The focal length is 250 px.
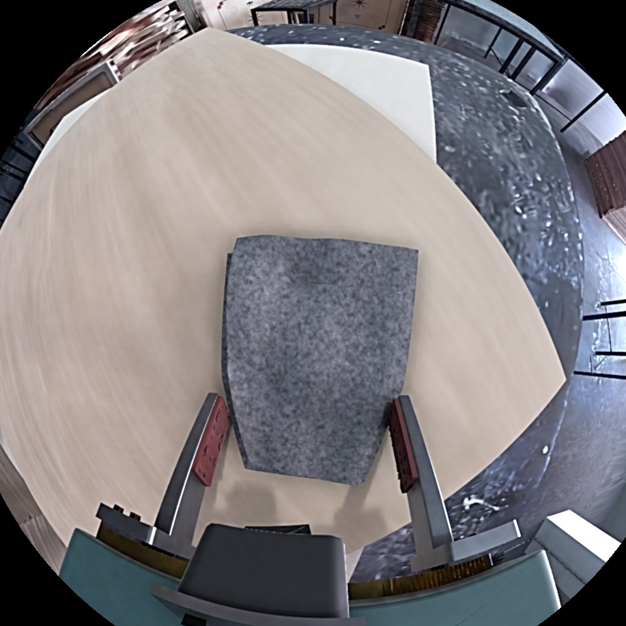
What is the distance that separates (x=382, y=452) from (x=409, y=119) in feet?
0.765

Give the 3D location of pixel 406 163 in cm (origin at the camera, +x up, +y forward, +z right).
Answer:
(9.6, 13.3, 5.7)

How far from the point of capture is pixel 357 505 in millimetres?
116

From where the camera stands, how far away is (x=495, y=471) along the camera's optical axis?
0.611ft

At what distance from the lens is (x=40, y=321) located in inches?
5.71

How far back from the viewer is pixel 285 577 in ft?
0.066

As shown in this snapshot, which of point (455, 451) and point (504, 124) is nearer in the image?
point (455, 451)

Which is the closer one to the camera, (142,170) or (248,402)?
(248,402)

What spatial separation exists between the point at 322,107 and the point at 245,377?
18.6 centimetres

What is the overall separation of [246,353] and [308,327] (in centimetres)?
3.1

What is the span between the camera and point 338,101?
0.142 metres

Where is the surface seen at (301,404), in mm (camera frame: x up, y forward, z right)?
(-42, 111, -6)

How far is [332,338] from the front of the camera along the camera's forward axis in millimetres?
113

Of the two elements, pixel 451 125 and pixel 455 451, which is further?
pixel 451 125

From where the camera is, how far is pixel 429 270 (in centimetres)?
12.6

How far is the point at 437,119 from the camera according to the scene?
0.760 feet

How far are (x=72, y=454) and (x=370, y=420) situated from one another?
0.264m
